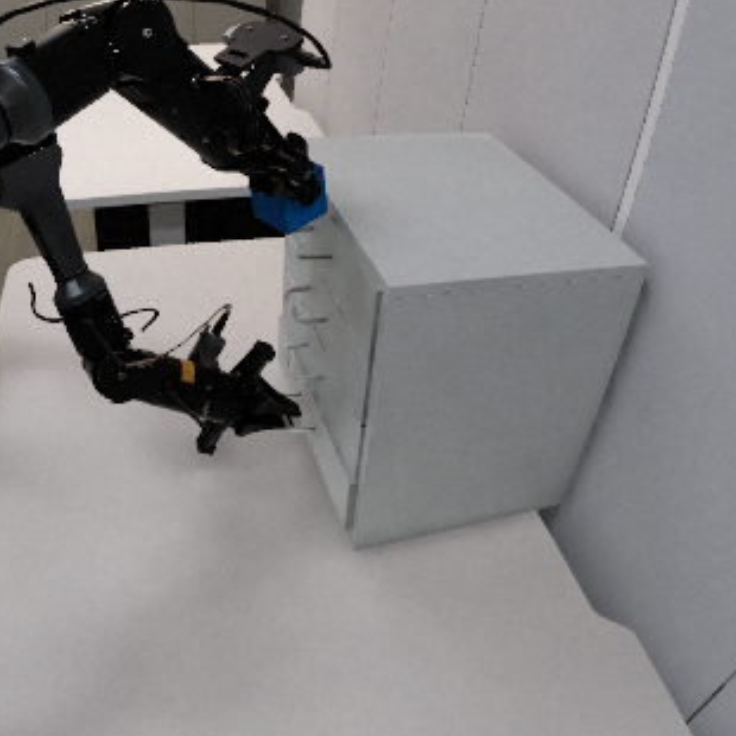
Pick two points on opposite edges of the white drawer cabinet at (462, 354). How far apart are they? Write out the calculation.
Real size ≈ 46.9 cm
Opposite edges: (462, 132), (462, 526)
Size in the image = 526 - 132 = 394 px
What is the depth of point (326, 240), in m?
0.71
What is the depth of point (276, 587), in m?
0.72
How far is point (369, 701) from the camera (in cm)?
62.1
